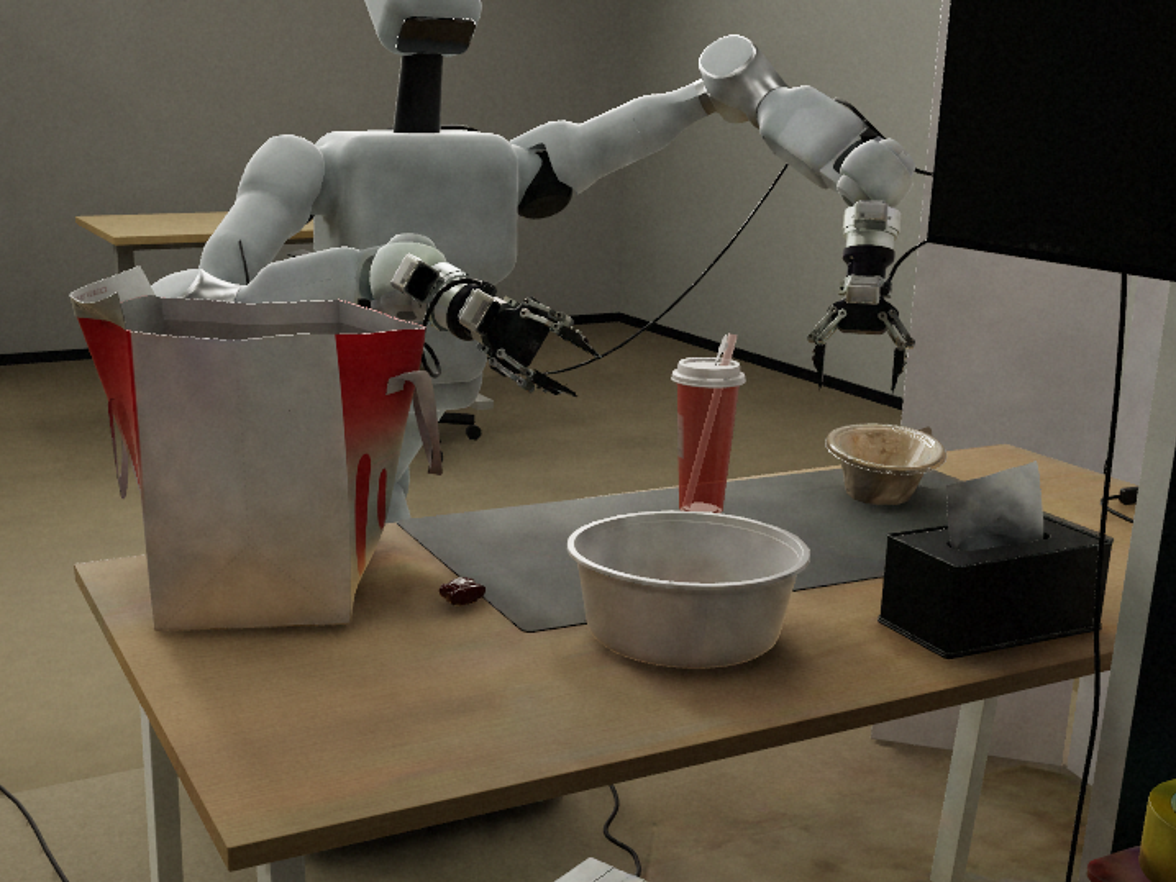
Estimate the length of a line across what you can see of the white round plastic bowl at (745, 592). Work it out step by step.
Physical size ≈ 20.3 cm
Edges: (580, 585), (792, 594)
Apparent size = sqrt((792 - 580)^2 + (594 - 585)^2) = 212 px
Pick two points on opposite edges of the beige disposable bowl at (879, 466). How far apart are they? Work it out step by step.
Physical size ≈ 13.1 cm
Edges: (841, 463), (944, 463)
Apparent size = 944 - 841 = 103 px
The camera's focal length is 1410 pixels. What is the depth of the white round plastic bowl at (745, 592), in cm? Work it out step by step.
Depth = focal length * physical size / apparent size = 1410 * 20.3 / 212 = 135.0 cm
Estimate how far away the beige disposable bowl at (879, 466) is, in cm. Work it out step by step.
Depth = focal length * physical size / apparent size = 1410 * 13.1 / 103 = 179.3 cm
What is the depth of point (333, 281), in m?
1.714
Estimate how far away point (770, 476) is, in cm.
199.3
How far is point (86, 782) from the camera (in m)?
2.632
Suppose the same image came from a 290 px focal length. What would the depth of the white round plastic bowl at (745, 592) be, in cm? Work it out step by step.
Depth = focal length * physical size / apparent size = 290 * 20.3 / 212 = 27.8 cm
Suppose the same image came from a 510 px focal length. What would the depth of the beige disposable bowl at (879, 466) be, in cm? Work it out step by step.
Depth = focal length * physical size / apparent size = 510 * 13.1 / 103 = 64.9 cm
